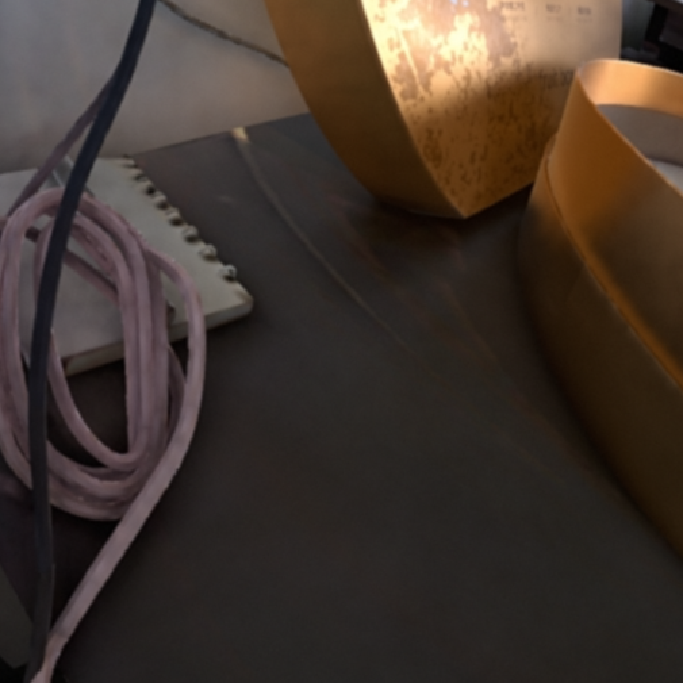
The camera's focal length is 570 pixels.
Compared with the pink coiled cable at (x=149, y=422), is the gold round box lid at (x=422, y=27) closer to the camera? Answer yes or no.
No.

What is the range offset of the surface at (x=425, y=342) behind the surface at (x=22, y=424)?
The surface at (x=425, y=342) sits deeper in the scene than the surface at (x=22, y=424), by 8.7 cm.

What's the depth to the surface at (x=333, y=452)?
Along the camera's viewing axis, the surface at (x=333, y=452) is 15.7 cm out.

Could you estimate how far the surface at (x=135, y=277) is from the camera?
The camera is separated from the surface at (x=135, y=277) by 13.3 cm.

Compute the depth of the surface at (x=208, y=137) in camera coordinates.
The estimated depth of the surface at (x=208, y=137) from the camera is 27.4 cm.

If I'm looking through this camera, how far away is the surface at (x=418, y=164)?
Looking through the camera, the surface at (x=418, y=164) is about 21.0 cm away.

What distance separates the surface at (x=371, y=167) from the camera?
The camera sees the surface at (x=371, y=167) at a depth of 22.9 cm.

